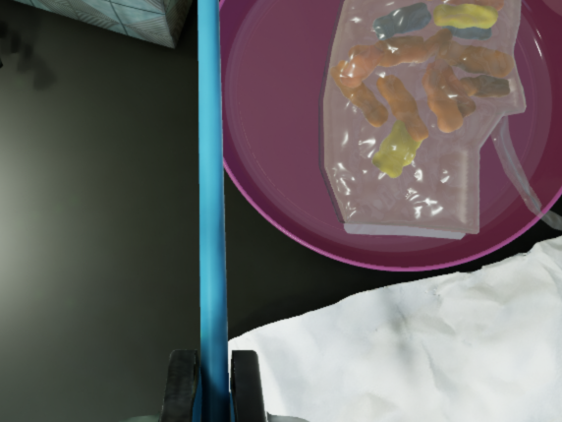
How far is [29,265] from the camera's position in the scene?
0.307 metres

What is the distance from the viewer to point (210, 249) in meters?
0.174

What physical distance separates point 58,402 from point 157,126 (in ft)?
0.476

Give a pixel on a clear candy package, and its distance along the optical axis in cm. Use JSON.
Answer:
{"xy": [423, 95], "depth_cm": 31.5}

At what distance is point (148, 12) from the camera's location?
0.956ft

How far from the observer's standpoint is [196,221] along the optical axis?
0.318 metres

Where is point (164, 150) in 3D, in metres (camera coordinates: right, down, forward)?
(-0.060, -0.031, 0.324)

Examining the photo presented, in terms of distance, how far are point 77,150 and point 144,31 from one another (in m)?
0.069

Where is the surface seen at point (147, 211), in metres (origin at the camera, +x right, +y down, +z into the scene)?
(-0.067, 0.000, 0.317)

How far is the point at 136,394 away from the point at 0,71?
0.181 metres

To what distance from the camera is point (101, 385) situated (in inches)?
11.79

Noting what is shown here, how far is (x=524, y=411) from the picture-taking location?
29.9 centimetres

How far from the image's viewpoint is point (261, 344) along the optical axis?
0.941ft

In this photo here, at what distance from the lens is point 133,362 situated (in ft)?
0.993

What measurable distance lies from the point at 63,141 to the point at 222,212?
0.568ft
